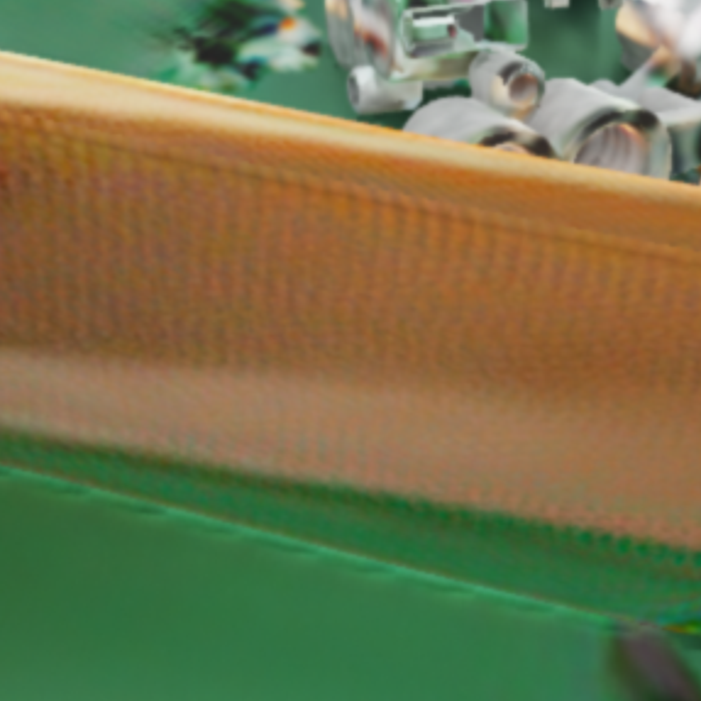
The depth of the wooden board near (306, 357) is 214 millimeters.
Checking point (199, 387) against point (57, 13), the farther from the camera turns out to be point (57, 13).
From where the picture was taken, point (475, 392) is about 211 millimeters away.
Seen from the camera, point (133, 418) lies at a depth of 238 millimeters.
Looking at point (304, 181) and point (426, 125), the camera sits closer to point (304, 181).
Measured from the camera, point (470, 389) is 211 millimeters away.
The segment joining the wooden board near (306, 357) and point (304, 181) has a length of 38 millimeters.
